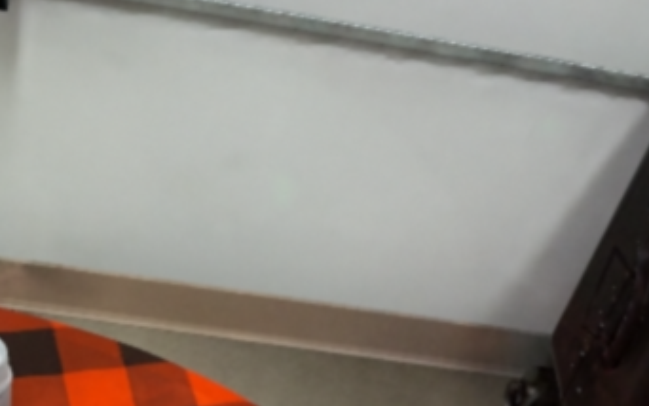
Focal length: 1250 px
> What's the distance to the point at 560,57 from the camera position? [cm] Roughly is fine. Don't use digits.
one hundred fifty-six centimetres
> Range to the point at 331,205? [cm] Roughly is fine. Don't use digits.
one hundred seventy-two centimetres
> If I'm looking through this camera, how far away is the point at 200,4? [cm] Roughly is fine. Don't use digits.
one hundred forty-eight centimetres
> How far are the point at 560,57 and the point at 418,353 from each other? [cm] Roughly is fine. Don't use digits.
fifty-six centimetres
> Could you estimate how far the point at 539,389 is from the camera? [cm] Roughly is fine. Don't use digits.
one hundred eighty-five centimetres
